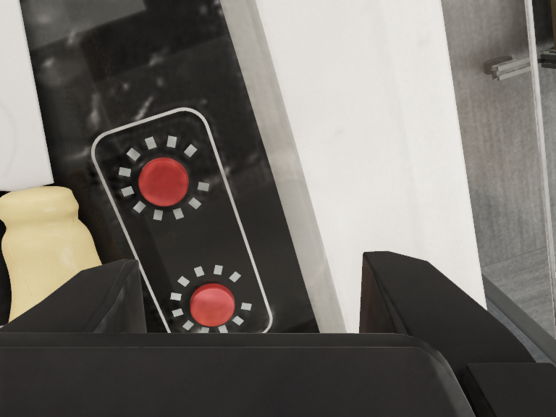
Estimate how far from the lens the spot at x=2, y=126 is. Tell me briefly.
Looks like 4.2in.
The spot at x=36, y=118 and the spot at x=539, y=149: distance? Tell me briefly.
Around 4.2in, point to point.
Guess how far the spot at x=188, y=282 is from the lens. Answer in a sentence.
The spot at x=188, y=282 sits about 5.2in away.
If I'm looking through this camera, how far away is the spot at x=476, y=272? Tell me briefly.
Around 5.8in.
